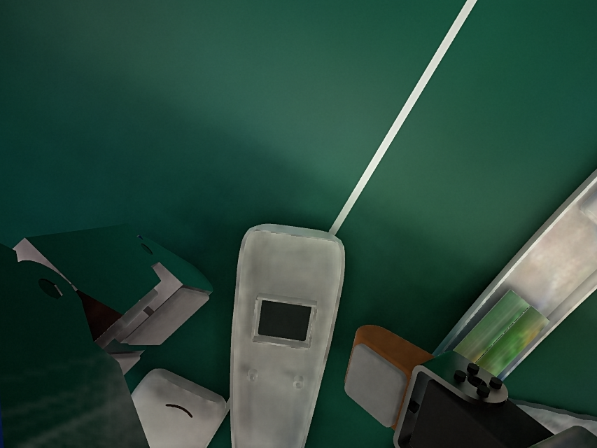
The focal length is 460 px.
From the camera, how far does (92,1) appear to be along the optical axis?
15.3 centimetres

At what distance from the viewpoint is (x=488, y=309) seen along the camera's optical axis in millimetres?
186

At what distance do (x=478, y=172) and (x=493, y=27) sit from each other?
50mm

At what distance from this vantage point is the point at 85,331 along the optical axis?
0.276ft

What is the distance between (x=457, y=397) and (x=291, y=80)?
119 mm

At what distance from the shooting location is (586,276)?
7.16 inches

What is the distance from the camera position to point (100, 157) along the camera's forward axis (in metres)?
0.17

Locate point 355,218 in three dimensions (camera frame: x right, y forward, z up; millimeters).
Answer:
(22, 179, 2)

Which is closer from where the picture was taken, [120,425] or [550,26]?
[120,425]

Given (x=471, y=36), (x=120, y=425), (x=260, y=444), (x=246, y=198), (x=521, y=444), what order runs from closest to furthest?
(x=120, y=425)
(x=521, y=444)
(x=471, y=36)
(x=246, y=198)
(x=260, y=444)

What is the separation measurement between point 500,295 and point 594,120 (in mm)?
73

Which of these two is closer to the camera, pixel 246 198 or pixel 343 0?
pixel 343 0

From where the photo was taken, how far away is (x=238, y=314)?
190mm

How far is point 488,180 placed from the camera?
0.562 feet

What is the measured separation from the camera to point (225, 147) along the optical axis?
16.9 centimetres

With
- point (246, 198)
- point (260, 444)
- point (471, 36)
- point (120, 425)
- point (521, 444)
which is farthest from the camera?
point (260, 444)

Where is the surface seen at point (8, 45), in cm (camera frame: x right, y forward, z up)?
(-9.8, 15.9, 6.0)

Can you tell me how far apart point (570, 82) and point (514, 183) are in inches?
1.53

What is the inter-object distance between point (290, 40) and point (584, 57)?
0.328 feet

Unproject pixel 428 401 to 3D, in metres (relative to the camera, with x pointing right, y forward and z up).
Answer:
(0.044, 0.154, -0.060)

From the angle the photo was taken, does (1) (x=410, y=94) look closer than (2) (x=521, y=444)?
No

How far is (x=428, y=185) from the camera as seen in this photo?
6.79 inches
